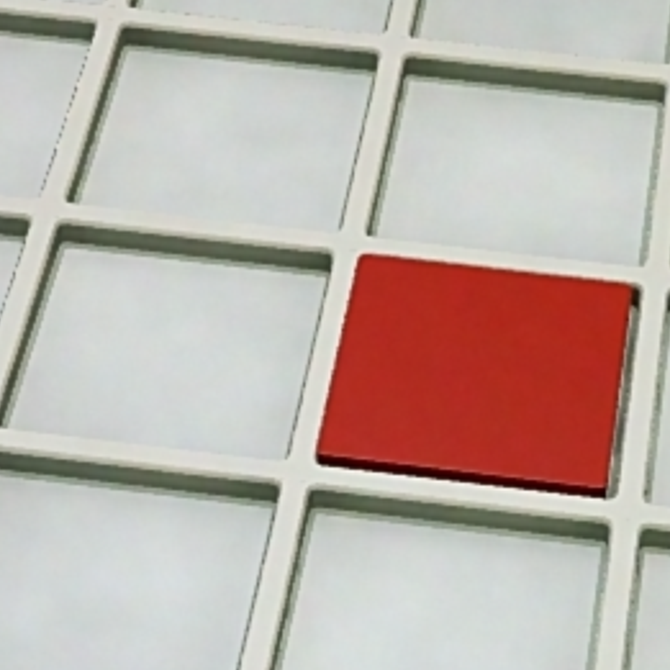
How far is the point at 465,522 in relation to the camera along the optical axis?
10.19 inches

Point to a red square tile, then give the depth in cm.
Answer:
[489, 417], 26.4 cm

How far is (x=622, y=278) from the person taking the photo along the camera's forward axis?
0.277 m

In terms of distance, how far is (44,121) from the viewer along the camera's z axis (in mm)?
296

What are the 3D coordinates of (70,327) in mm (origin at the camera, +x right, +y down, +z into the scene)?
(-25, -1, 276)

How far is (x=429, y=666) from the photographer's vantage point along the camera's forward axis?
0.815 feet

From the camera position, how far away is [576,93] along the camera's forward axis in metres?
0.299

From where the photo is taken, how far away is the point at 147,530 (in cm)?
25.9

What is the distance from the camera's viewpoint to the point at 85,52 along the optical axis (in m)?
0.303

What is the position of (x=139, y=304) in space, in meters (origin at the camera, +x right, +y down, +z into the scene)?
(-0.018, -0.003, 0.278)

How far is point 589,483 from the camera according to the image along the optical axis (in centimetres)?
25.9
